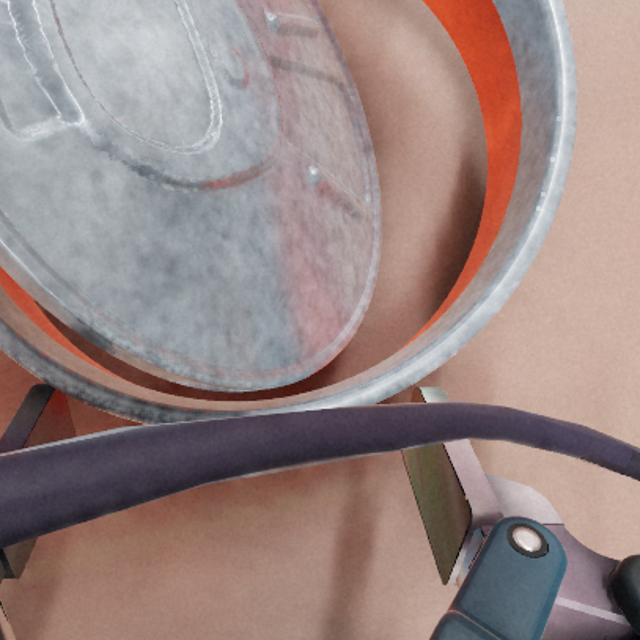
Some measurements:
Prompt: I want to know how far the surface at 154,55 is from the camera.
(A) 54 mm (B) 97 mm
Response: B

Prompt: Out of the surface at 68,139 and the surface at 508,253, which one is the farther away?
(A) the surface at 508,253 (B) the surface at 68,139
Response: A

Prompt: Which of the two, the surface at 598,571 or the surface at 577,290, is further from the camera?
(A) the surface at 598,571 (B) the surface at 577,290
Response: B

